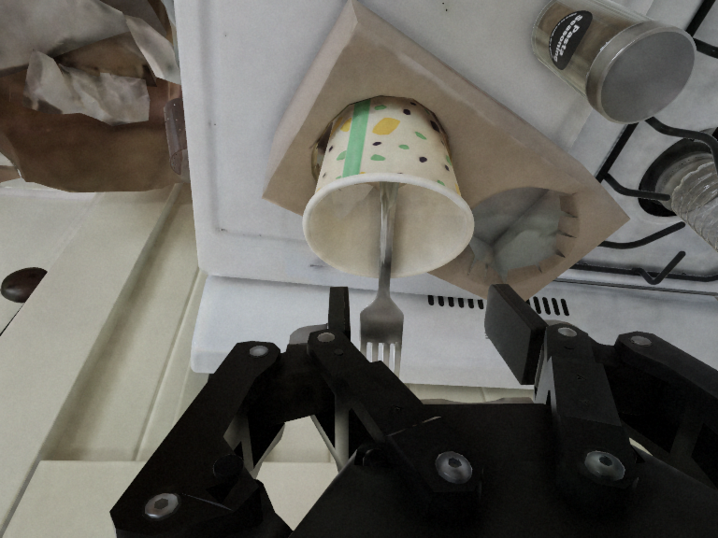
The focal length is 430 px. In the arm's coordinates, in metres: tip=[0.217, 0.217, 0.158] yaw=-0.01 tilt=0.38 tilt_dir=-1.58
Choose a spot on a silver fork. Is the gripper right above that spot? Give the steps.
Silver fork: pixel (380, 318)
Where the gripper would land: (389, 166)
Gap right in the image ≈ -0.005 m
Gap up in the image ≈ -0.073 m
Image right, in the arm's axes = (cos(yaw), sin(yaw)) = (cos(-0.01), sin(-0.01)) = (1.000, -0.010)
Image up, in the arm's axes = (-sin(yaw), cos(yaw)) = (0.010, 1.000)
Move = gap right * image right + gap up * image up = -0.005 * (1.000, -0.010) + (-0.073) * (0.010, 1.000) = (-0.006, -0.073) m
New position = tip + move = (0.217, 0.217) + (-0.006, -0.073) = (0.211, 0.144) m
Distance to move = sqrt((-0.006)^2 + (-0.073)^2) = 0.073 m
Lined up (within 0.02 m)? 0.073 >= 0.02, so no
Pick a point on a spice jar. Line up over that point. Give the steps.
Spice jar: pixel (569, 55)
Where the gripper would land: (389, 166)
Gap right in the image ≈ 0.093 m
Gap up in the image ≈ 0.060 m
Image right, in the arm's axes = (cos(yaw), sin(yaw)) = (cos(-0.01), sin(-0.01)) = (1.000, -0.010)
Image up, in the arm's axes = (-sin(yaw), cos(yaw)) = (0.010, 1.000)
Move = gap right * image right + gap up * image up = 0.093 * (1.000, -0.010) + 0.060 * (0.010, 1.000) = (0.094, 0.059) m
New position = tip + move = (0.217, 0.217) + (0.094, 0.059) = (0.311, 0.276) m
Distance to move = sqrt(0.094^2 + 0.059^2) = 0.111 m
Lined up to begin with (within 0.02 m)? 0.111 >= 0.02, so no
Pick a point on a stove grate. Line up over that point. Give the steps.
Stove grate: pixel (635, 272)
Where the gripper would land: (389, 166)
Gap right in the image ≈ 0.304 m
Gap up in the image ≈ -0.193 m
Image right, in the arm's axes = (cos(yaw), sin(yaw)) = (cos(-0.01), sin(-0.01)) = (1.000, -0.010)
Image up, in the arm's axes = (-sin(yaw), cos(yaw)) = (0.010, 1.000)
Move = gap right * image right + gap up * image up = 0.304 * (1.000, -0.010) + (-0.193) * (0.010, 1.000) = (0.302, -0.196) m
New position = tip + move = (0.217, 0.217) + (0.302, -0.196) = (0.519, 0.021) m
Distance to move = sqrt(0.302^2 + (-0.196)^2) = 0.360 m
Lined up to begin with (within 0.02 m)? 0.360 >= 0.02, so no
